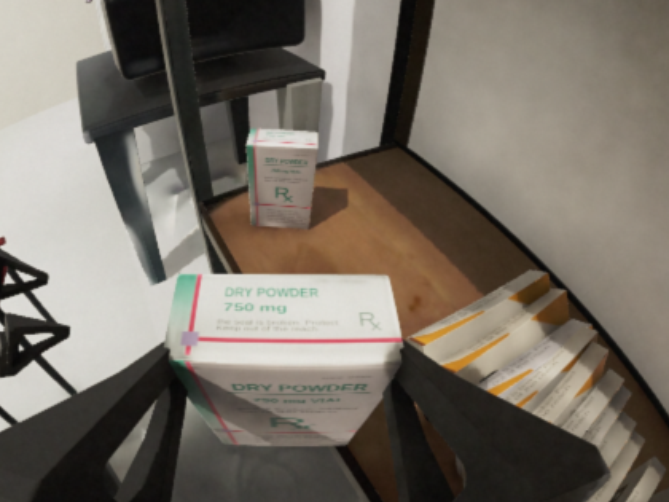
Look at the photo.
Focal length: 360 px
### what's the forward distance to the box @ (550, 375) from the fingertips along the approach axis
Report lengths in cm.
5.0

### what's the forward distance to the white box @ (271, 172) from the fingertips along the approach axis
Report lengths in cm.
26.4

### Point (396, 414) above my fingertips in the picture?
no

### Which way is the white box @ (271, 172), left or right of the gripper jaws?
left

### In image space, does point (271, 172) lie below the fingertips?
no

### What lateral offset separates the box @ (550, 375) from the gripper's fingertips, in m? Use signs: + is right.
+0.186

